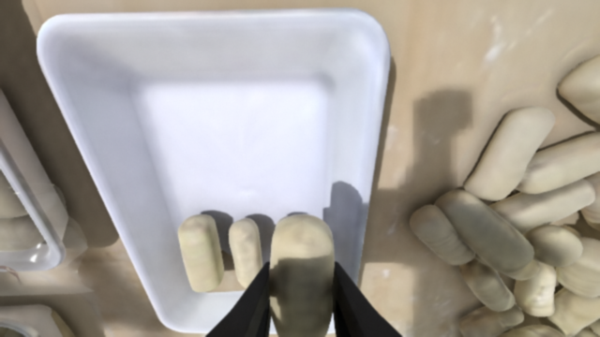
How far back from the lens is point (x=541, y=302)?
Point (x=541, y=302) appears at a camera distance of 0.17 m.
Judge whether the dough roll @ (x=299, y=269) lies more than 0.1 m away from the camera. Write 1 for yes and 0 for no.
0
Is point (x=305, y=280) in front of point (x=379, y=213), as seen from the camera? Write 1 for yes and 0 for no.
1
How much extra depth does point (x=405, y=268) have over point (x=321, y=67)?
The additional distance from the camera to point (x=405, y=268), beyond point (x=321, y=67), is 0.07 m.
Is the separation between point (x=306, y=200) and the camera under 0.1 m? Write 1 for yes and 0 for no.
0
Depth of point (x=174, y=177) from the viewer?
Looking through the camera, point (x=174, y=177) is about 0.15 m away.
